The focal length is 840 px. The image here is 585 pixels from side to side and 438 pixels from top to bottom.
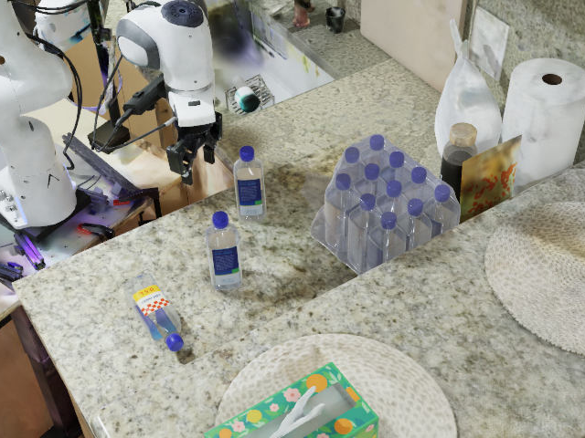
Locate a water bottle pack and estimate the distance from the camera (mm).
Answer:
(378, 220), 1582 mm

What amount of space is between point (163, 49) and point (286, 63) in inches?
45.10

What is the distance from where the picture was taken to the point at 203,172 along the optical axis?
7.612 ft

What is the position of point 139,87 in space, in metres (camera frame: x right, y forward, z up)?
(-0.456, 2.515, 0.393)

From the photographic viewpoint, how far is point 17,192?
190.2cm

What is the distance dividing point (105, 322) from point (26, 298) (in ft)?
0.596

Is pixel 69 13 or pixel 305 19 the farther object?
pixel 305 19

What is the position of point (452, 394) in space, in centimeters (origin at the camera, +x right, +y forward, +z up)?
(26.0, 137.1, -28.5)

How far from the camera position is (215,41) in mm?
2757

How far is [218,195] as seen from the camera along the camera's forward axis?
1.908 metres

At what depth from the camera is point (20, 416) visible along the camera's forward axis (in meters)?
2.501

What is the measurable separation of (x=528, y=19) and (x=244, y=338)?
94.3 cm

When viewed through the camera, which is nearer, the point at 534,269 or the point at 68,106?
the point at 534,269

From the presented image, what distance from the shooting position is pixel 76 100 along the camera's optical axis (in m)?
3.328

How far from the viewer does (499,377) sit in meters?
1.393

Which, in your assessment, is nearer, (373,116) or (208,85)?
(208,85)

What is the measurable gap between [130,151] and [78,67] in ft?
3.257

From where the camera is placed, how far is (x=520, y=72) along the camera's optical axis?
5.684 feet
